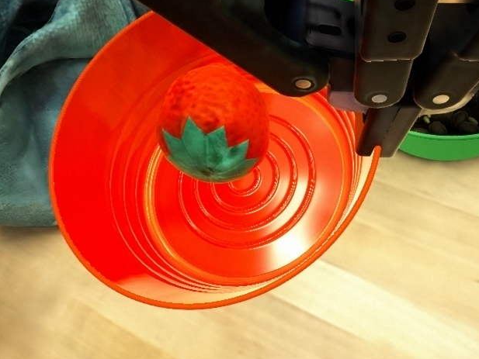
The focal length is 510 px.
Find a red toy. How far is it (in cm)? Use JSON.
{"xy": [216, 113], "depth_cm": 17.9}
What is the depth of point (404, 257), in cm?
25.4
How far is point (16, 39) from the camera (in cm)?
31.7
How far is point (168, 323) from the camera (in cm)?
27.6
